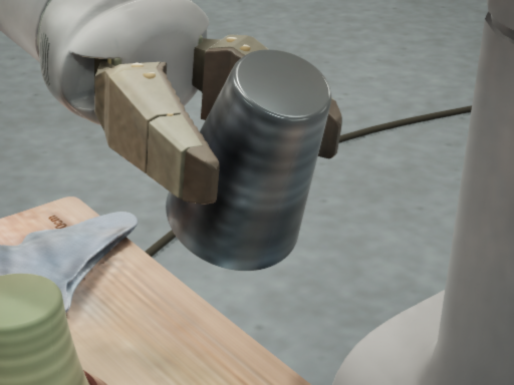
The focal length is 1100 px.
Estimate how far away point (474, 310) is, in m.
0.952
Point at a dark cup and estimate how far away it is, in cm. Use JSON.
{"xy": [268, 143], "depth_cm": 52.6}
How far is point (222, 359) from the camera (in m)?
0.845
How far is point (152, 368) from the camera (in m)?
0.837
